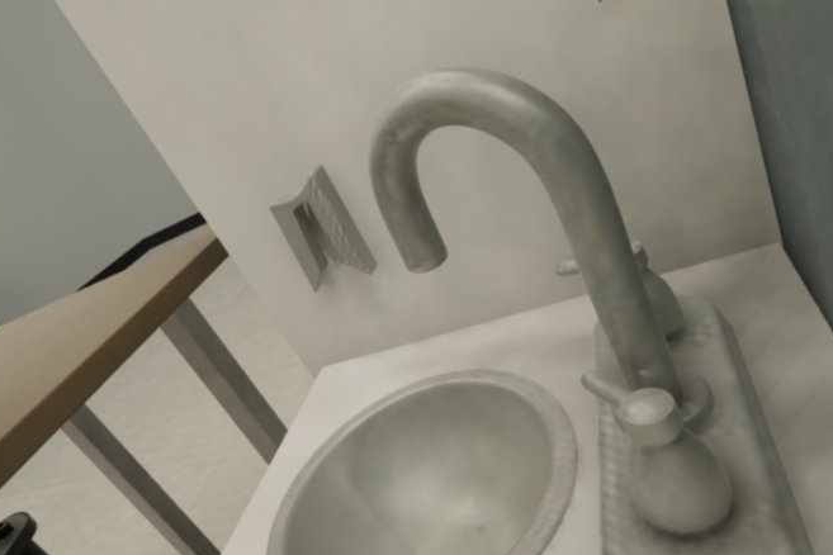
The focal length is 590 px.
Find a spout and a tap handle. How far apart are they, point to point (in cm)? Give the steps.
Spout: at (445, 91), depth ~ 19.0 cm
Tap handle: at (700, 503), depth ~ 17.4 cm
Offset across the image ~ 14.7 cm
Depth offset = 19.0 - 17.4 = 1.6 cm
Straight-line distance = sqrt(offset across the image**2 + depth offset**2) = sqrt(14.7**2 + 1.6**2) = 14.8 cm
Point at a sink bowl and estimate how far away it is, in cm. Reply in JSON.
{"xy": [453, 518], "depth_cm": 33.1}
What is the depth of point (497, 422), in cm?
32.6
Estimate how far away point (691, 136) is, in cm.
28.7
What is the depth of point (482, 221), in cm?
34.0
